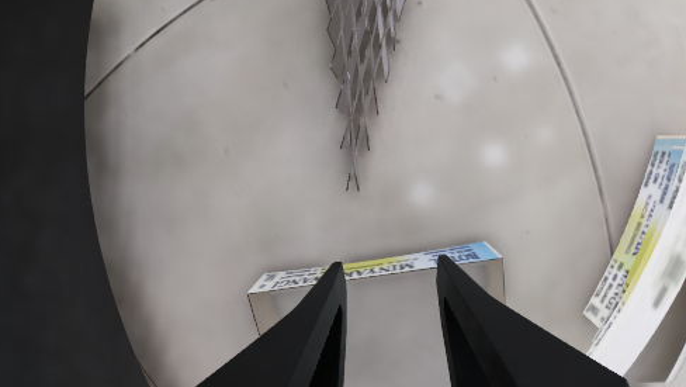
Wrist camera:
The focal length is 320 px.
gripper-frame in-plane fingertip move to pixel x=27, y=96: left 18.6 centimeters and up 7.8 centimeters
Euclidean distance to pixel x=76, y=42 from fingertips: 22.4 centimeters
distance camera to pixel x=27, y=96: 8.8 centimeters
